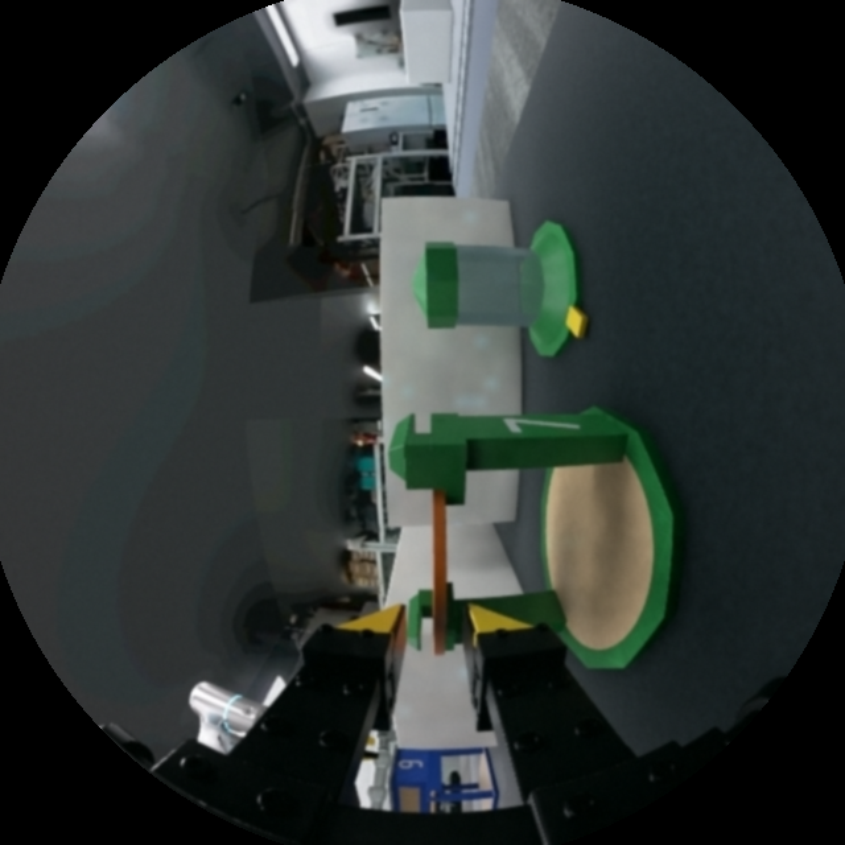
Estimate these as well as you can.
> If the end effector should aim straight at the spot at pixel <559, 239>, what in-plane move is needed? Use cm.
Go 8.5 centimeters to the right and 21.4 centimeters up.
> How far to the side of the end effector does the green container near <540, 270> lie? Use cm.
7.2 centimeters to the right to line up with the green container near <540, 270>.
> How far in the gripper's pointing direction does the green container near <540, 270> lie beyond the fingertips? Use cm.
4.4 centimeters along the approach axis.
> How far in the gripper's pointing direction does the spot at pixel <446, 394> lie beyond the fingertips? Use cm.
The spot at pixel <446, 394>: 18.1 centimeters.
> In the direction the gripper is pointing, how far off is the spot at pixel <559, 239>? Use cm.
3.0 centimeters forward.
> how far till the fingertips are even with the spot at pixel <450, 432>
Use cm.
About 0.6 centimeters, forward only.
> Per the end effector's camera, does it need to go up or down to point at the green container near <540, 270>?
Move up in the image.
